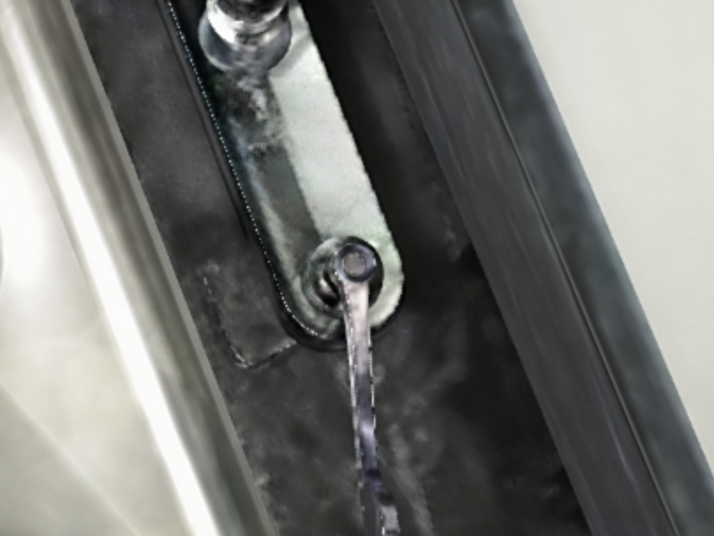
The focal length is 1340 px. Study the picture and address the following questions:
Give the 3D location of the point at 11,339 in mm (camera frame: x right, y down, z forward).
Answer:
(-169, 35, 653)

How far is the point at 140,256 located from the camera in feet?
2.126

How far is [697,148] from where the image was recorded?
34.6 centimetres

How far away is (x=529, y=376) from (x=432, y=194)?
0.266 ft

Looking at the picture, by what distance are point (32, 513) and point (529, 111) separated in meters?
0.342

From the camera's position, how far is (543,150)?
1.421 ft

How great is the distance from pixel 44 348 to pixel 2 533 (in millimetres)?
90

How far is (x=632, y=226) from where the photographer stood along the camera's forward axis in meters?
0.412

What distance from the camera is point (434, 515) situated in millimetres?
519

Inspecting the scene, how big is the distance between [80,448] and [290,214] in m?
0.210

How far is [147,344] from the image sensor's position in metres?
0.652

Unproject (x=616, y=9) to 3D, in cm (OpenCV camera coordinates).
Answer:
(7.0, -7.0, 36.1)

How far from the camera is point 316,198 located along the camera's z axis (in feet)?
1.660

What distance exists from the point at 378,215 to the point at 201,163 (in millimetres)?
74

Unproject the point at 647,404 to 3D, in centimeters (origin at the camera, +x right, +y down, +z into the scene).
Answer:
(9.2, 4.3, 42.7)

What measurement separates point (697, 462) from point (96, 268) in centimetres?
33.6

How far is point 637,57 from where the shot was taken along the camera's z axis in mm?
360

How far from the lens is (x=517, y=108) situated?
0.434 meters
